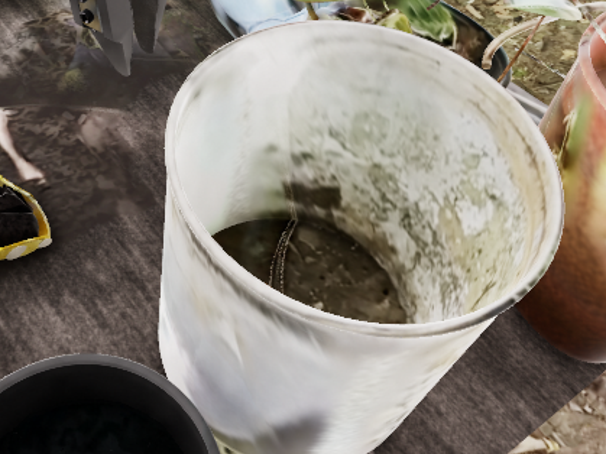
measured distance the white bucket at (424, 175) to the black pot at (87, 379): 0.23 m
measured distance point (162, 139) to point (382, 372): 0.32 m
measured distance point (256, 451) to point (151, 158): 0.25 m
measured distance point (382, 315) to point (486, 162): 0.16 m
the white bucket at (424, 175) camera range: 0.42 m
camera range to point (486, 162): 0.37 m
